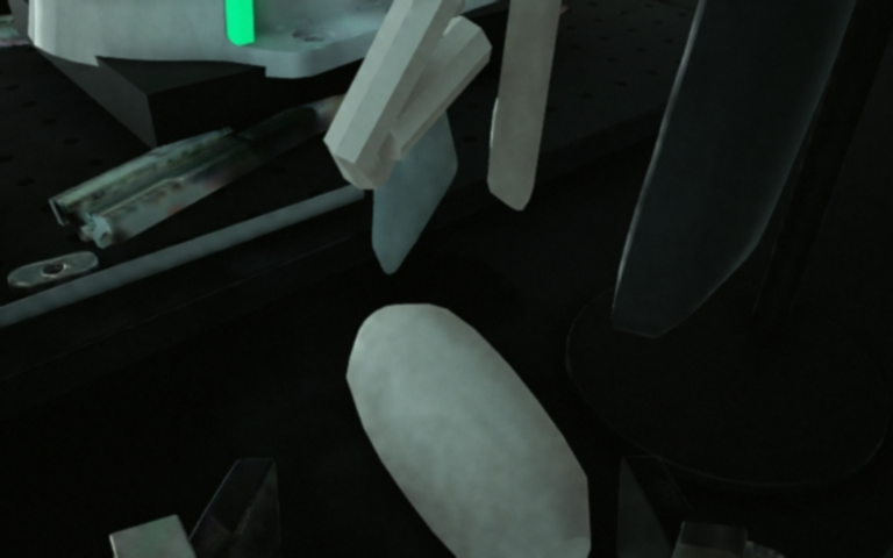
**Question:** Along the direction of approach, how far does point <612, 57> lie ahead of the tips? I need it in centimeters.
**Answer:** I'd say 27.2 cm.

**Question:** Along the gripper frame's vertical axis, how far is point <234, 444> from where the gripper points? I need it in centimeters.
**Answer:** The up/down move of the end effector in its own frame that lines it up with point <234, 444> is 1.3 cm down.

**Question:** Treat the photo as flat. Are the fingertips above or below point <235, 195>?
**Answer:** In the photo, the fingertips are below point <235, 195>.

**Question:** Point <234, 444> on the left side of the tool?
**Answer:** Yes.

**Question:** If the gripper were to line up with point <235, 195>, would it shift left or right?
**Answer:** Left.

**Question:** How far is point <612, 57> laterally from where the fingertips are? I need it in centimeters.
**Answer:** 8.6 cm to the right to line up with point <612, 57>.

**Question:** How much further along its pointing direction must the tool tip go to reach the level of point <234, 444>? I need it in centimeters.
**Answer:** I'd say 4.7 cm.

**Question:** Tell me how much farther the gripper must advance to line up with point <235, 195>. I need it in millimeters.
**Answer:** Looks like 127 mm.

